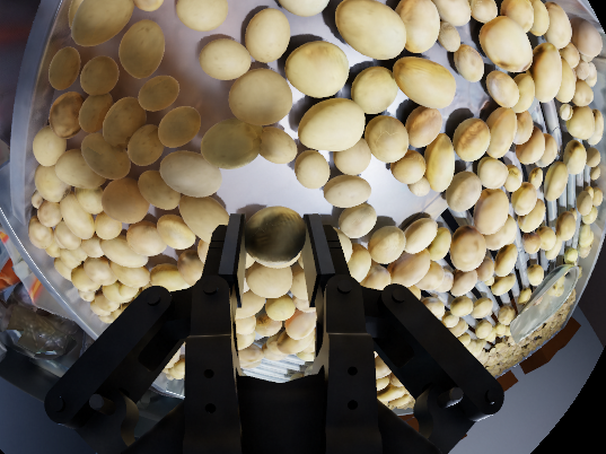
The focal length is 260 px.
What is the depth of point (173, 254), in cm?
25.8
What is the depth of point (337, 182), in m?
0.18
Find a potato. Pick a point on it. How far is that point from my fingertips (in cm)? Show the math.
Where the fingertips would meet: at (274, 238), depth ≈ 11.5 cm
Potato: at (272, 246), depth ≈ 10.3 cm
Forward = object depth - fingertip depth = 10.3 - 11.5 = -1.2 cm
Right of the fingertips ≈ -0.1 cm
Down from the fingertips ≈ 0.1 cm
Total distance = sqrt(forward^2 + right^2 + down^2) = sqrt((-1.2)^2 + (-0.1)^2 + 0.1^2) = 1.2 cm
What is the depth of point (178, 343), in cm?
7.8
